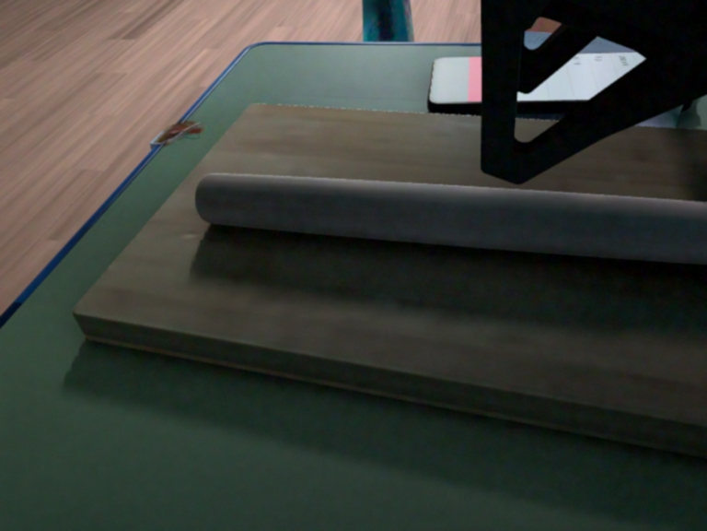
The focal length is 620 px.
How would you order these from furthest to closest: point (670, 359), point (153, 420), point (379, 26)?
point (379, 26) → point (153, 420) → point (670, 359)

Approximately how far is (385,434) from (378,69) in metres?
0.324

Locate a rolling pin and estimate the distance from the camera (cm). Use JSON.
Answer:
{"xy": [408, 204], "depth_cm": 27.1}

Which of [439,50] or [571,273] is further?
[439,50]

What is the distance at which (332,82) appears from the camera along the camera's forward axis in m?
0.467

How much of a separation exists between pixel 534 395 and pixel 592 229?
3.02 inches

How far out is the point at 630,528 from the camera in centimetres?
19.9

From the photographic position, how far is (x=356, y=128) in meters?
0.373

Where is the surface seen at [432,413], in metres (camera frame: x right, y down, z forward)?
(0.030, 0.056, 0.238)

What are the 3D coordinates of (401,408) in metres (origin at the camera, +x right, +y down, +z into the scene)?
(0.019, 0.055, 0.241)

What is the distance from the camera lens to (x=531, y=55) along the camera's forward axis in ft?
0.744

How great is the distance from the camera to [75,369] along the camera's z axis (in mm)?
273

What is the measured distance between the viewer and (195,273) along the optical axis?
28.7cm

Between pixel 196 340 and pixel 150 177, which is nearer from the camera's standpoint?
pixel 196 340

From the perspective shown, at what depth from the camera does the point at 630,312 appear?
0.801 feet

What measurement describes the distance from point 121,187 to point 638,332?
0.298m

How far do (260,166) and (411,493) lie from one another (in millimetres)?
205

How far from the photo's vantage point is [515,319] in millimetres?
247
